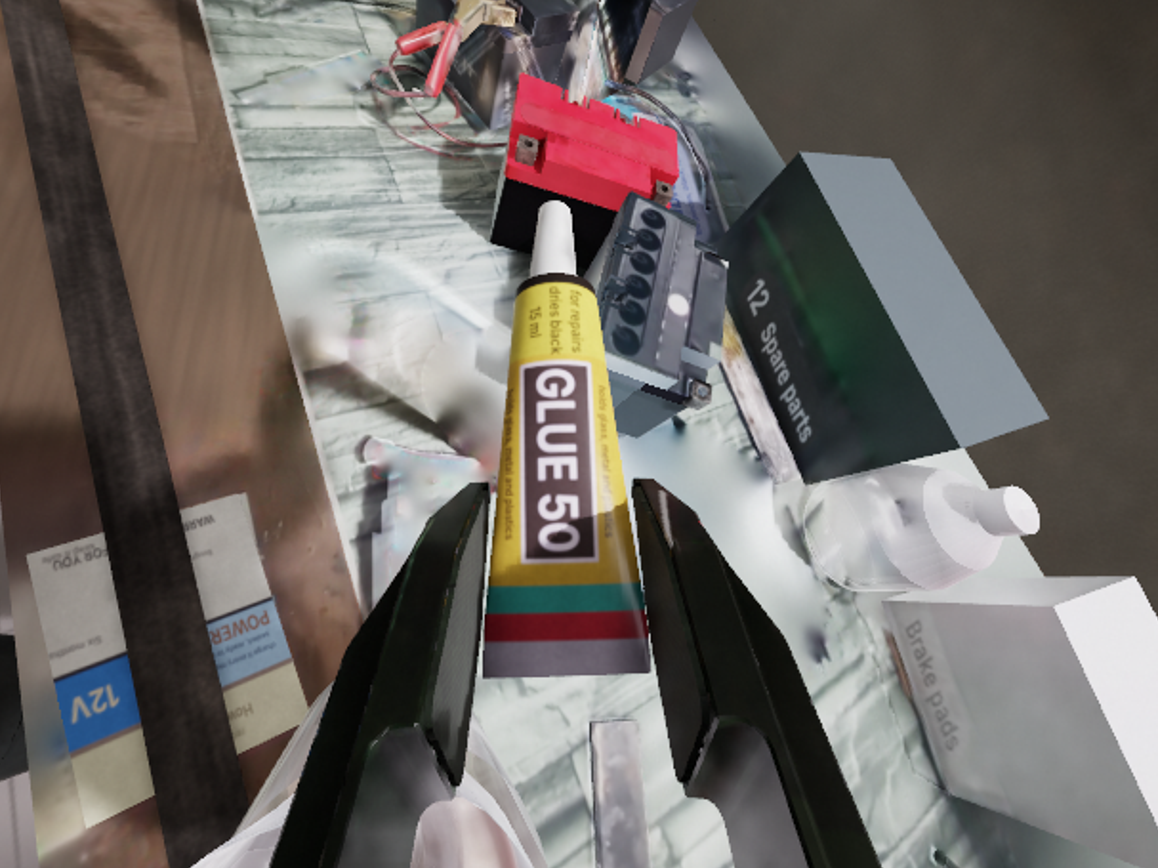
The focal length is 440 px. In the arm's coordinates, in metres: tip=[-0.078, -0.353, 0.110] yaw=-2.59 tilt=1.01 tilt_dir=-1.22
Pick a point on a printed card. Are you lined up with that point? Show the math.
Printed card: at (96, 672)
Going straight down, the gripper lands at: (470, 544)
Error right in the picture ≈ -0.157 m
Error up in the picture ≈ -0.056 m
Picture right, in the arm's axes = (cos(yaw), sin(yaw)) = (cos(-2.59), sin(-2.59)) = (-0.852, -0.524)
Picture up, in the arm's axes = (-sin(yaw), cos(yaw)) = (0.524, -0.852)
Move = error right · picture right + error up · picture up = -0.157 · (-0.852, -0.524) + (-0.056) · (0.524, -0.852) = (0.104, 0.130) m
Target = tip + move = (-0.078, -0.353) + (0.104, 0.130) = (0.026, -0.223) m
Length of the move = √(0.104² + 0.130²) = 0.166 m
Lined up (within 0.02 m)? 0.166 ≥ 0.02, so no
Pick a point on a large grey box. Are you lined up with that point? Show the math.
Large grey box: at (811, 327)
Going straight down, the gripper lands at: (470, 544)
Error right in the picture ≈ 0.226 m
Error up in the picture ≈ 0.151 m
Picture right, in the arm's axes = (cos(yaw), sin(yaw)) = (cos(-2.59), sin(-2.59)) = (-0.852, -0.524)
Picture up, in the arm's axes = (-sin(yaw), cos(yaw)) = (0.524, -0.852)
Move = error right · picture right + error up · picture up = 0.226 · (-0.852, -0.524) + 0.151 · (0.524, -0.852) = (-0.113, -0.247) m
Target = tip + move = (-0.078, -0.353) + (-0.113, -0.247) = (-0.191, -0.600) m
Length of the move = √((-0.113)² + (-0.247)²) = 0.272 m
Lined up (within 0.02 m)? 0.272 ≥ 0.02, so no
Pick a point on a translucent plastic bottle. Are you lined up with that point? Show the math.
Translucent plastic bottle: at (889, 519)
Going straight down, the gripper lands at: (470, 544)
Error right in the picture ≈ 0.244 m
Error up in the picture ≈ 0.015 m
Picture right, in the arm's axes = (cos(yaw), sin(yaw)) = (cos(-2.59), sin(-2.59)) = (-0.852, -0.524)
Picture up, in the arm's axes = (-sin(yaw), cos(yaw)) = (0.524, -0.852)
Move = error right · picture right + error up · picture up = 0.244 · (-0.852, -0.524) + 0.015 · (0.524, -0.852) = (-0.200, -0.141) m
Target = tip + move = (-0.078, -0.353) + (-0.200, -0.141) = (-0.278, -0.494) m
Length of the move = √((-0.200)² + (-0.141)²) = 0.245 m
Lined up (within 0.02 m)? 0.245 ≥ 0.02, so no
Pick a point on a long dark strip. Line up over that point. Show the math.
Long dark strip: at (65, 178)
Going straight down, the gripper lands at: (470, 544)
Error right in the picture ≈ -0.246 m
Error up in the picture ≈ 0.199 m
Picture right, in the arm's axes = (cos(yaw), sin(yaw)) = (cos(-2.59), sin(-2.59)) = (-0.852, -0.524)
Picture up, in the arm's axes = (-sin(yaw), cos(yaw)) = (0.524, -0.852)
Move = error right · picture right + error up · picture up = -0.246 · (-0.852, -0.524) + 0.199 · (0.524, -0.852) = (0.314, -0.041) m
Target = tip + move = (-0.078, -0.353) + (0.314, -0.041) = (0.236, -0.394) m
Length of the move = √(0.314² + (-0.041)²) = 0.317 m
Lined up before the move (within 0.02 m)? 0.317 ≥ 0.02, so no
